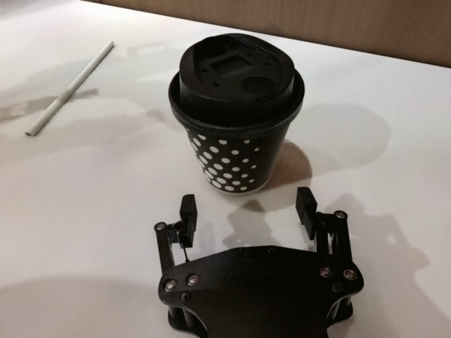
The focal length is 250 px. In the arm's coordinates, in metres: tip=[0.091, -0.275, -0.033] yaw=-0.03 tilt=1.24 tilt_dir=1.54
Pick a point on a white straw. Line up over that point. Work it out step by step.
White straw: pixel (101, 54)
Going straight down, the gripper lands at: (245, 223)
Offset right in the image ≈ -0.193 m
Offset up in the image ≈ 0.289 m
Image right, in the arm's axes = (cos(yaw), sin(yaw)) = (cos(-0.03), sin(-0.03)) = (1.000, -0.030)
Image up, in the arm's axes = (-sin(yaw), cos(yaw)) = (0.030, 1.000)
Move = offset right × image right + offset up × image up = -0.193 × (1.000, -0.030) + 0.289 × (0.030, 1.000) = (-0.184, 0.295) m
Target = tip + move = (0.091, -0.275) + (-0.184, 0.295) = (-0.093, 0.020) m
Length of the move = √((-0.184)² + 0.295²) = 0.348 m
Lined up already (within 0.02 m)? 0.348 ≥ 0.02, so no
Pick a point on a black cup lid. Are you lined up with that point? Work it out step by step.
Black cup lid: pixel (244, 56)
Going straight down, the gripper lands at: (245, 223)
Offset right in the image ≈ 0.005 m
Offset up in the image ≈ 0.071 m
Image right, in the arm's axes = (cos(yaw), sin(yaw)) = (cos(-0.03), sin(-0.03)) = (1.000, -0.030)
Image up, in the arm's axes = (-sin(yaw), cos(yaw)) = (0.030, 1.000)
Move = offset right × image right + offset up × image up = 0.005 × (1.000, -0.030) + 0.071 × (0.030, 1.000) = (0.007, 0.071) m
Target = tip + move = (0.091, -0.275) + (0.007, 0.071) = (0.098, -0.204) m
Length of the move = √(0.007² + 0.071²) = 0.071 m
Lined up (within 0.02 m)? 0.071 ≥ 0.02, so no
